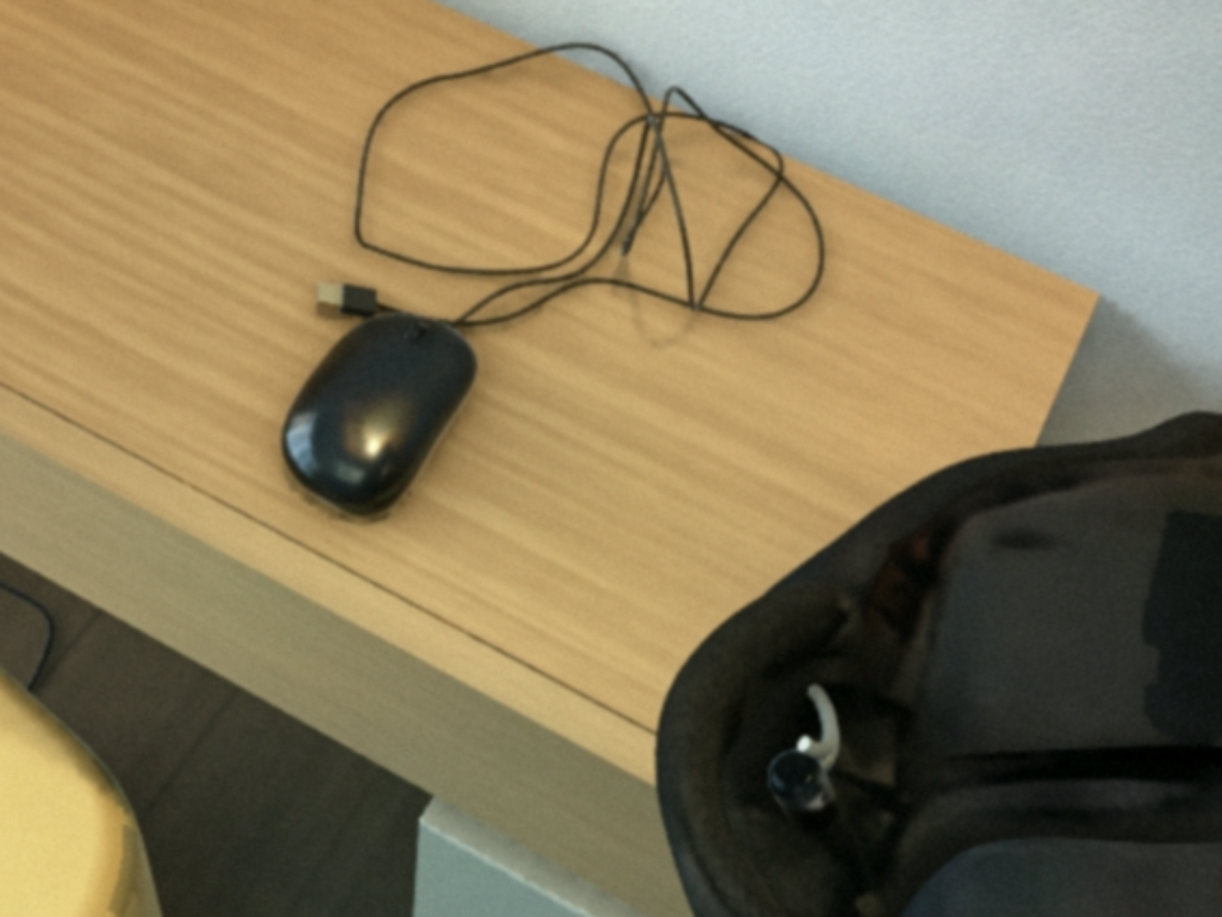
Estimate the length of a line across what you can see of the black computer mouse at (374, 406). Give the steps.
Actual size ≈ 6.7 cm
Edges: (314, 369), (436, 445)
Apparent size = √((436 − 314)² + (445 − 369)²) = 144 px
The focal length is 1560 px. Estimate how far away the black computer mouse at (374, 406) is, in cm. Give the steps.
Depth = focal length × actual size ÷ apparent size = 1560 × 6.7 ÷ 144 = 72.6 cm
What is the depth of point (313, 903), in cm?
141.0
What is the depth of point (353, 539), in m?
0.694
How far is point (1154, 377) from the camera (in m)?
0.837
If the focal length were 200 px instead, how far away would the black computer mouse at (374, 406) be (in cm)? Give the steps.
Depth = focal length × actual size ÷ apparent size = 200 × 6.7 ÷ 144 = 9.3 cm
